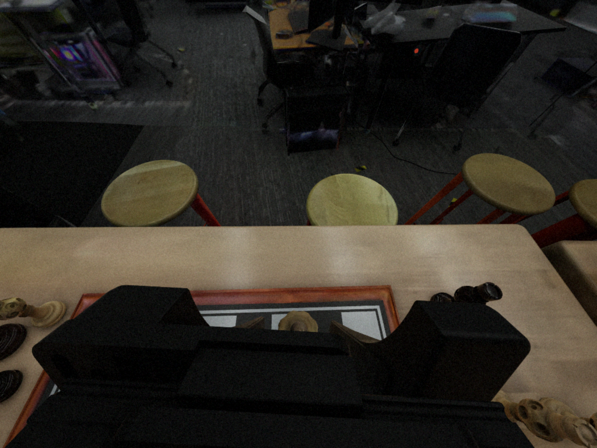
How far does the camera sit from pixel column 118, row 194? about 72.8 cm
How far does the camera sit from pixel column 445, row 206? about 158.7 cm
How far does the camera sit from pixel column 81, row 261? about 27.2 cm
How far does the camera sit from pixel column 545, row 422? about 15.4 cm
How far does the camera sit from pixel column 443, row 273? about 27.3 cm
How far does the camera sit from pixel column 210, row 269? about 26.9 cm
